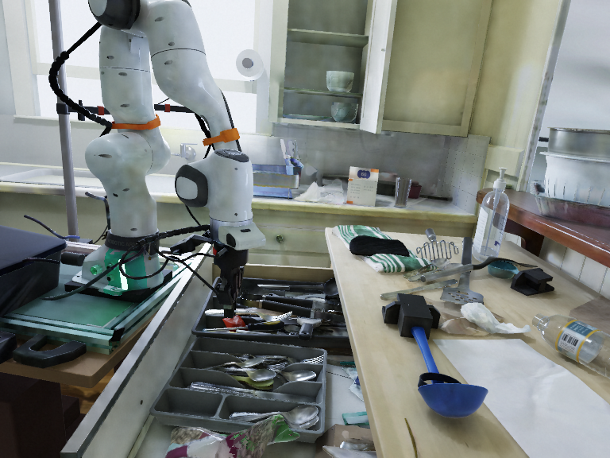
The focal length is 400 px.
[INFO] camera range to pixel (504, 169) (mm): 1099
[INFO] sensor-to-grey cutlery tray seen at (173, 393) distance (mm): 750
[INFO] the open cabinet door seen at (376, 56) depth estimate (mm): 1615
[INFO] camera distance difference pixel (606, 167) vs pixel (565, 454) (mm): 490
